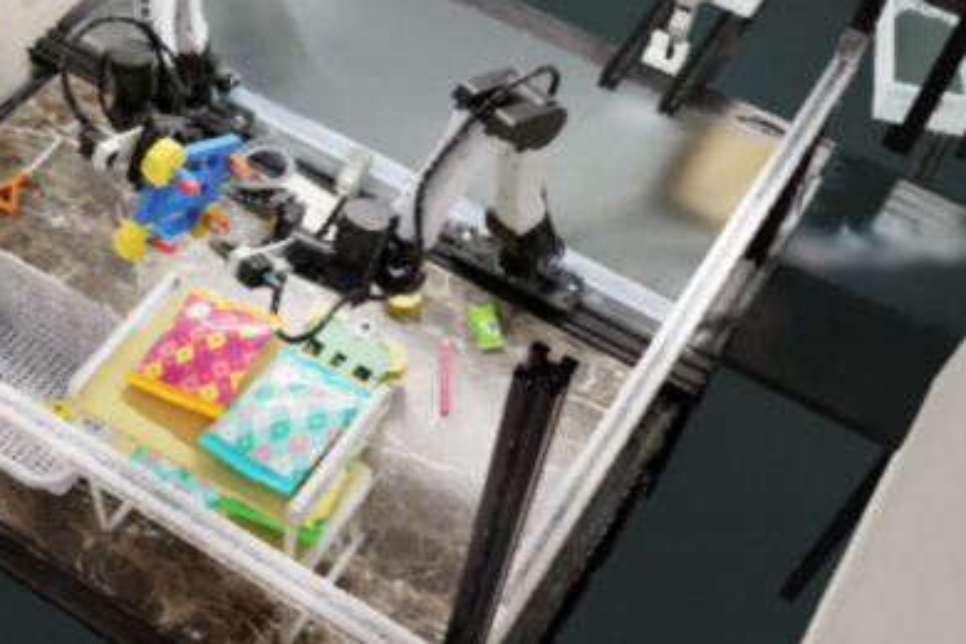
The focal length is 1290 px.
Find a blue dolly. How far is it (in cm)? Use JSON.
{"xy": [164, 196], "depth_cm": 160.4}
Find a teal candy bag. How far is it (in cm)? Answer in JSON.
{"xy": [251, 434], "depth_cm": 137.6}
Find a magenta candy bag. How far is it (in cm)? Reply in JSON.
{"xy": [211, 362], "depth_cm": 142.5}
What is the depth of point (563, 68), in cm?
223.1
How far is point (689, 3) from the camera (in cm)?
216.5
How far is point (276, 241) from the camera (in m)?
1.608
